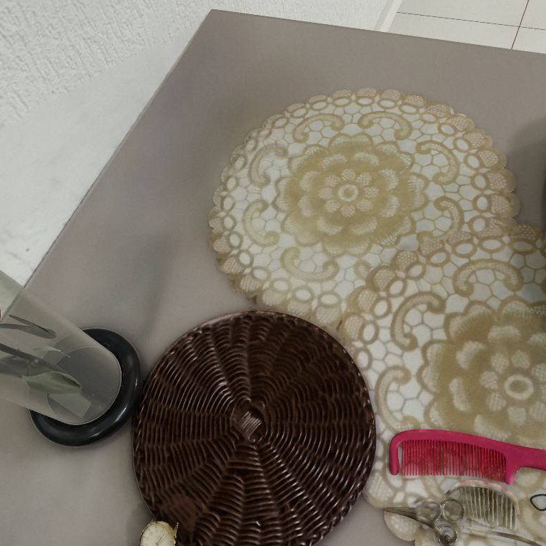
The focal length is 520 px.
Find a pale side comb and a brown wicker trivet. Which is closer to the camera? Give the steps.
Pale side comb: at (491, 485), depth ≈ 46.3 cm
Brown wicker trivet: at (241, 420), depth ≈ 53.1 cm
Compare the depths: 46.3 < 53.1
Closer to the camera: pale side comb
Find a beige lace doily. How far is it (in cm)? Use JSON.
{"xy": [421, 341], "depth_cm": 53.8}
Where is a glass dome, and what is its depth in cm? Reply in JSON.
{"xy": [129, 365], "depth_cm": 57.0}
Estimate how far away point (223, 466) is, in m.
0.514
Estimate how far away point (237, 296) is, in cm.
60.6
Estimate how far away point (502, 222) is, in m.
0.583
